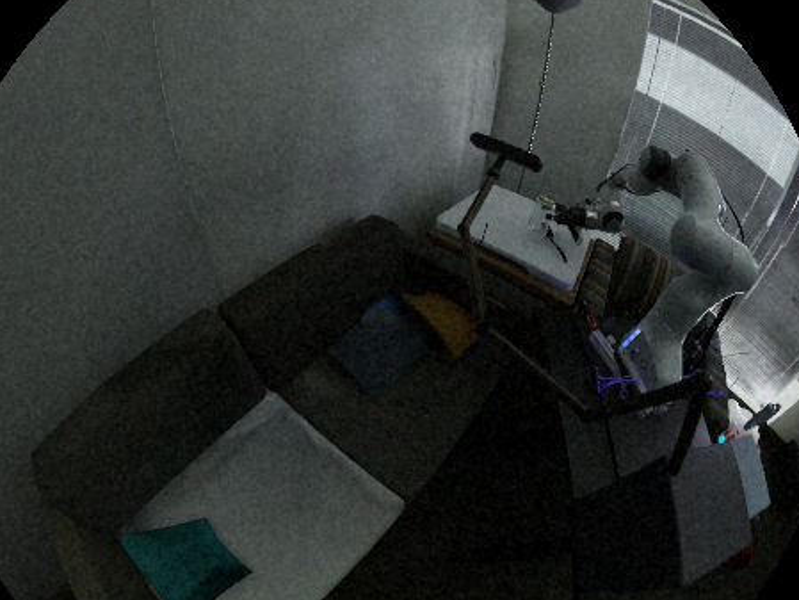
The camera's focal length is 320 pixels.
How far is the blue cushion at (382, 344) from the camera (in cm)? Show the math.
Physical span ≈ 22.1 cm
Edge pixels: (358, 320), (407, 369)
Apparent span = √((407 − 358)² + (369 − 320)²) = 69 px
Depth = focal length × physical span / apparent span = 320 × 22.1 / 69 = 102.5 cm
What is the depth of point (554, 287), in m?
1.012
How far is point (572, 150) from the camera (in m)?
1.381
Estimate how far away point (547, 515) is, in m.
1.061
